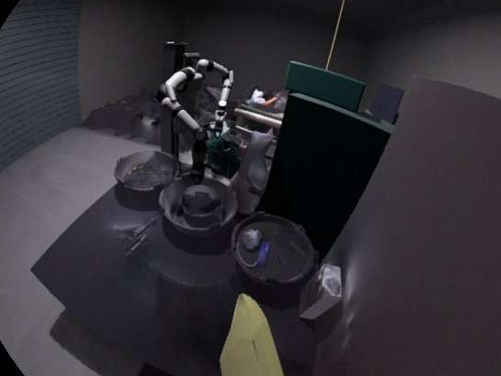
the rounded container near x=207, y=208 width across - 20.8 centimeters.
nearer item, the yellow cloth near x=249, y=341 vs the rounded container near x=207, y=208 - The yellow cloth.
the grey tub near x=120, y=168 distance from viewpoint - 104.7 centimeters.
